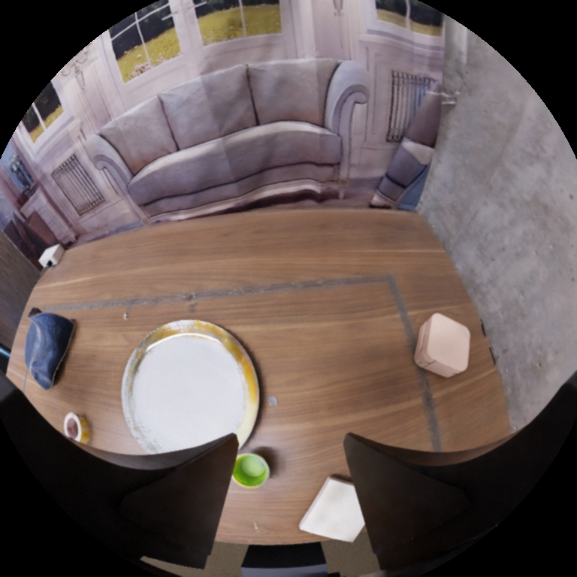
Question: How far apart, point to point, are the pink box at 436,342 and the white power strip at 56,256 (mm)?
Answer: Approximately 1174 millimetres.

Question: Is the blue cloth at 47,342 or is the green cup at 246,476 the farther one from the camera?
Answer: The blue cloth is the farther one.

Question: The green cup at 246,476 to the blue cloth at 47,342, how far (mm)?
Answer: Approximately 535 millimetres.

